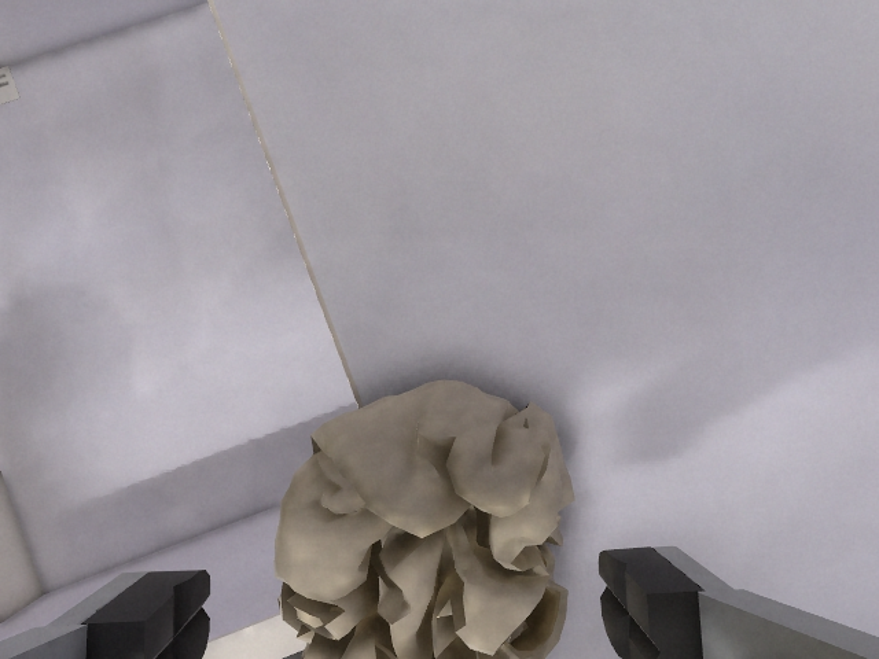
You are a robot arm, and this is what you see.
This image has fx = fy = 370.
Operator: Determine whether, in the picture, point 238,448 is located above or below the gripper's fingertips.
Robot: Above
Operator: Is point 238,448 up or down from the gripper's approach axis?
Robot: down
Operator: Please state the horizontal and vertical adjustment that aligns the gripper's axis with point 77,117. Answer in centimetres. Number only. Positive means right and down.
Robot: -24.7, -22.1
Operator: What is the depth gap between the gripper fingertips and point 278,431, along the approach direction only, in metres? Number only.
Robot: 0.197
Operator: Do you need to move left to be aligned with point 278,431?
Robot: Yes
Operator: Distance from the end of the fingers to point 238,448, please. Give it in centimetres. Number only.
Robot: 23.7
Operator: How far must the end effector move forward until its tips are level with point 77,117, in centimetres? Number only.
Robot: 18.5
